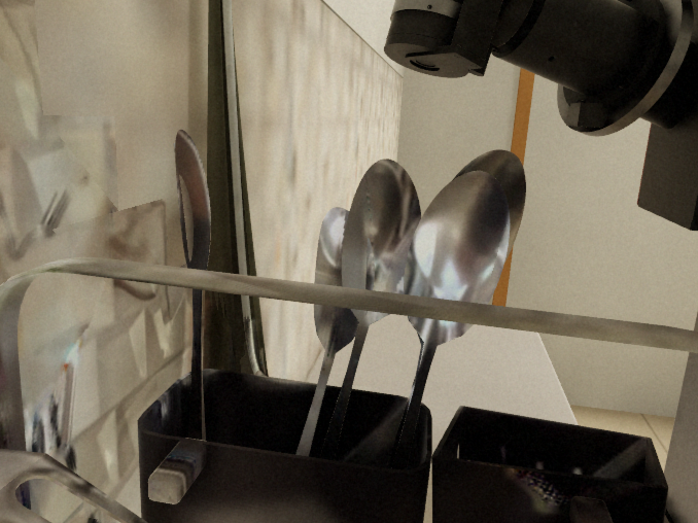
- the long metal utensil near column 183, row 186 distance from lens (m): 0.29
- range to the cutlery near column 458, row 244 (m): 0.25
- nearer item, the spoon near column 334, row 329 vs point column 212, row 488: point column 212, row 488
- farther from viewpoint point column 252, row 450 vs point column 621, row 42: point column 621, row 42
- range to point column 384, row 171 (m): 0.28
